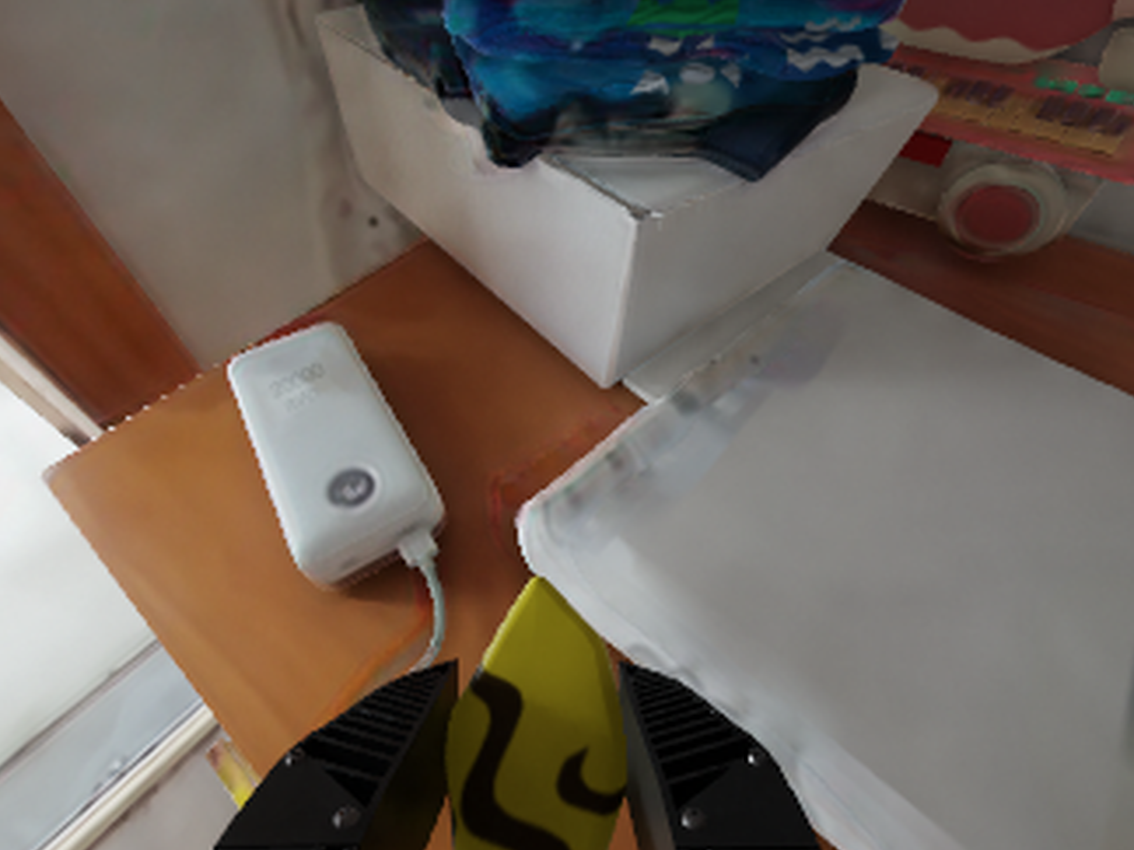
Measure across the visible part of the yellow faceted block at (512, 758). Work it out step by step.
True span ~ 4.2 cm
Opposite edges: (445, 763), (625, 750)
Span in the image = sqrt((625 - 445)**2 + (763 - 750)**2) = 180 px
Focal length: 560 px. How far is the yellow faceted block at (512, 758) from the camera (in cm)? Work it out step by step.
Depth = focal length * true span / span in the image = 560 * 4.2 / 180 = 13.1 cm
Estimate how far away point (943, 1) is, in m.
0.379
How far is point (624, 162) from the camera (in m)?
0.260
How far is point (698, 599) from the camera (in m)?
0.228
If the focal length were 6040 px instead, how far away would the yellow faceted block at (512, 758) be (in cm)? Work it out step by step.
Depth = focal length * true span / span in the image = 6040 * 4.2 / 180 = 140.9 cm
